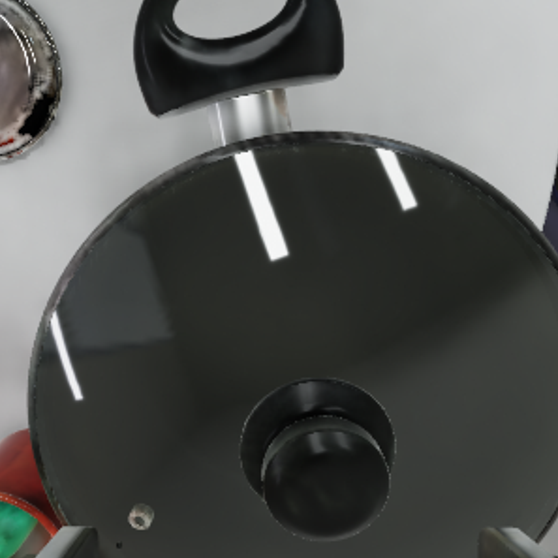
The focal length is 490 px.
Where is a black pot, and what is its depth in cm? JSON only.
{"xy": [290, 49], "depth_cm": 18.4}
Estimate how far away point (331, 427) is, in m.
0.167
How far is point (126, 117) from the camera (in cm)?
29.0
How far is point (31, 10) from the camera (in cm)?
27.3
